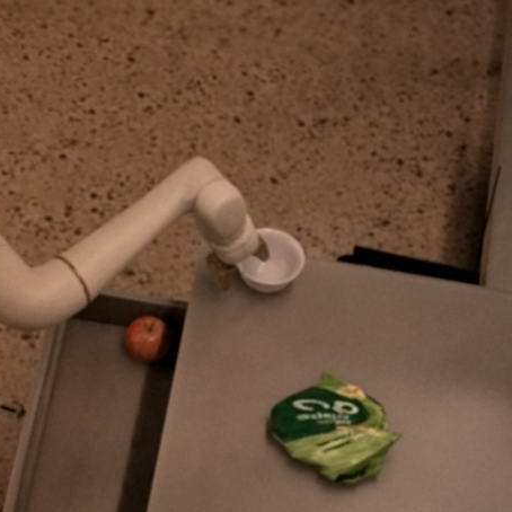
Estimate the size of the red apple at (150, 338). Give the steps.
Actual size ≈ 8.0 cm
Edges: (126, 338), (171, 338)
Size in the image = 171 - 126 = 45 px
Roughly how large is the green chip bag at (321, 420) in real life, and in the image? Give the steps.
Actual size ≈ 19.1 cm
Edges: (285, 398), (383, 457)
Size in the image = sqrt((383 - 285)^2 + (457 - 398)^2) = 114 px
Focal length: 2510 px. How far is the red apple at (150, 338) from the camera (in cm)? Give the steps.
Depth = focal length * actual size / size in the image = 2510 * 8.0 / 45 = 446.2 cm
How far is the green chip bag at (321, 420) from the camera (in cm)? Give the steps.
Depth = focal length * actual size / size in the image = 2510 * 19.1 / 114 = 420.5 cm
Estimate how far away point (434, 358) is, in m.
4.29
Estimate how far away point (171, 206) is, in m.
4.02
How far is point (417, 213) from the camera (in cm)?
552.8
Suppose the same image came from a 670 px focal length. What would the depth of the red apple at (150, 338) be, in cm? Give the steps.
Depth = focal length * actual size / size in the image = 670 * 8.0 / 45 = 119.1 cm
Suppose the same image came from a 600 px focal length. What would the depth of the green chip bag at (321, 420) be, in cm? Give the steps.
Depth = focal length * actual size / size in the image = 600 * 19.1 / 114 = 100.5 cm
